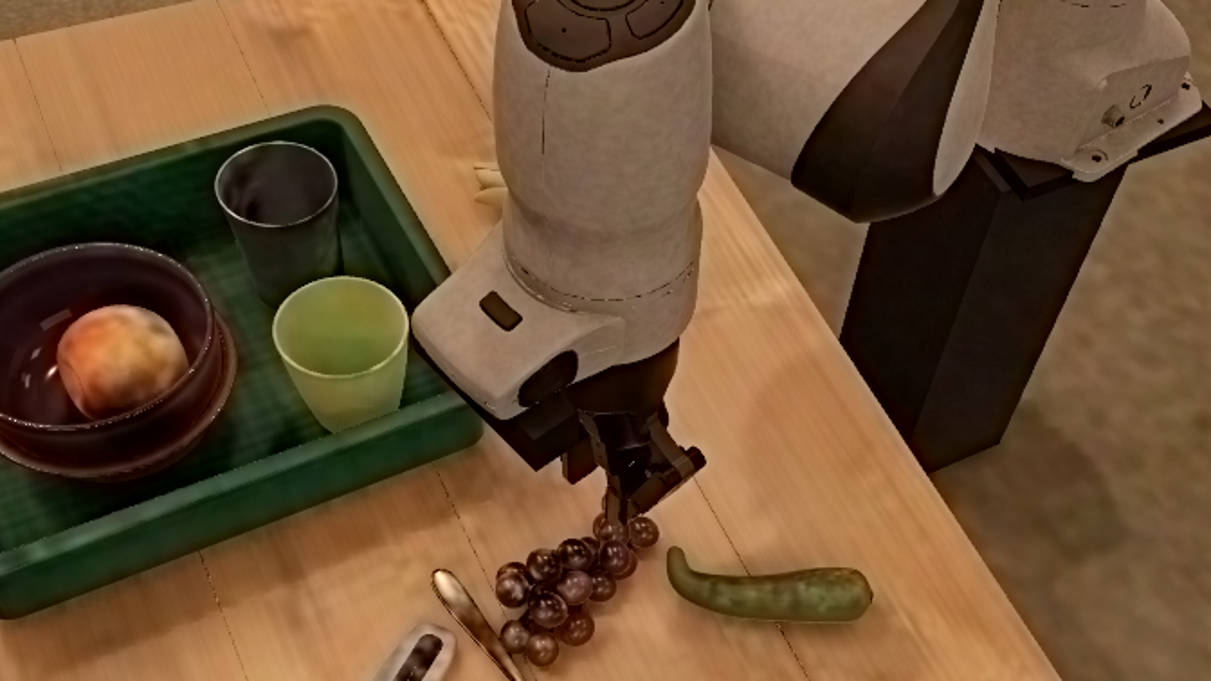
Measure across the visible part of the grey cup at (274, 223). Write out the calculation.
Real span ≈ 7.1 cm
Endpoints: (236, 239), (338, 197)
Apparent span = √((338 − 236)² + (239 − 197)²) = 110 px
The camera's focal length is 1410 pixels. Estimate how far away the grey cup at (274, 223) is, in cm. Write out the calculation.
Depth = focal length × real span ÷ apparent span = 1410 × 7.1 ÷ 110 = 91.0 cm
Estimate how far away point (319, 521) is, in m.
0.881
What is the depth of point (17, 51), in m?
1.058
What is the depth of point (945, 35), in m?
0.562
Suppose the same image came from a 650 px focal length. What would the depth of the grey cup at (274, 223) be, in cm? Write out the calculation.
Depth = focal length × real span ÷ apparent span = 650 × 7.1 ÷ 110 = 42.0 cm
